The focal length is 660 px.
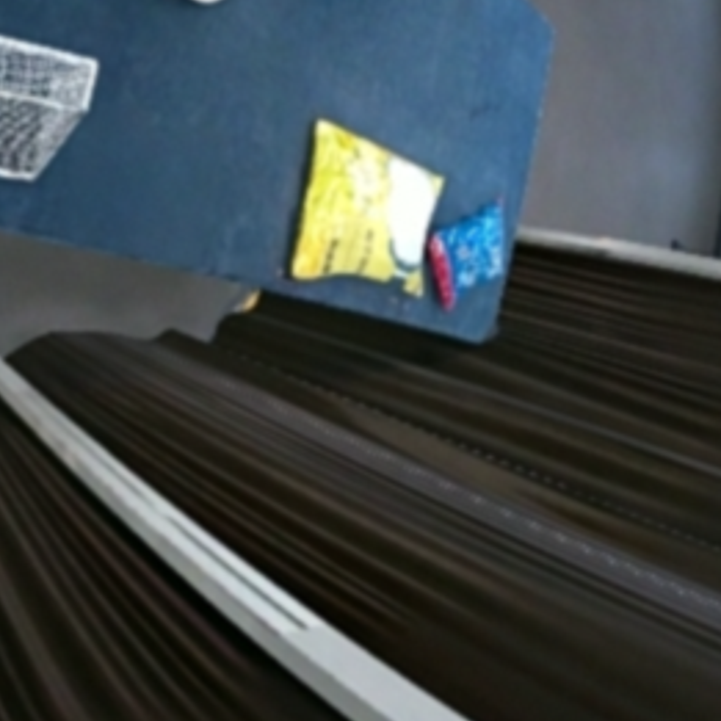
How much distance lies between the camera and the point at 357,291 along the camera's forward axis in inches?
33.70

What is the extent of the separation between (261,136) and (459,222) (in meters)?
0.374

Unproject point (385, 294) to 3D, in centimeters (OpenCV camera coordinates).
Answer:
(3.4, -9.0, 89.7)

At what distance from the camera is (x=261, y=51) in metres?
0.657

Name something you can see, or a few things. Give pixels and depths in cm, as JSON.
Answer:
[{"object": "white mesh rack", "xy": [62, 133], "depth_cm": 45.7}, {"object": "yellow snack bag", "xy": [343, 205], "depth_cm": 75.0}]

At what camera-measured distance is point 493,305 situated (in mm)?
1109

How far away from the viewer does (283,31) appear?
2.200 feet

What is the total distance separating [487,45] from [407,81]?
0.214 m

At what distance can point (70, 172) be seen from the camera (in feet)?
1.775

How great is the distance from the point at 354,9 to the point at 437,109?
0.671ft

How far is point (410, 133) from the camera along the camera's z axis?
0.859 m

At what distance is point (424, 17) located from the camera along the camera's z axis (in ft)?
2.717

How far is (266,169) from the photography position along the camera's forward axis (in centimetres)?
70.3

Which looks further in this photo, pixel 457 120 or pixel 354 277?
pixel 457 120

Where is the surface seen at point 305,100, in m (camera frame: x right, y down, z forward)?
(-0.058, -0.298, 0.717)

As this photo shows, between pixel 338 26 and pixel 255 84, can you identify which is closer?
pixel 255 84

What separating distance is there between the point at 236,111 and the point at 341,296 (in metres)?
0.277

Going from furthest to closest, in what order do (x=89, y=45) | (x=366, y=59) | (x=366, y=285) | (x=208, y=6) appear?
(x=366, y=285)
(x=366, y=59)
(x=208, y=6)
(x=89, y=45)
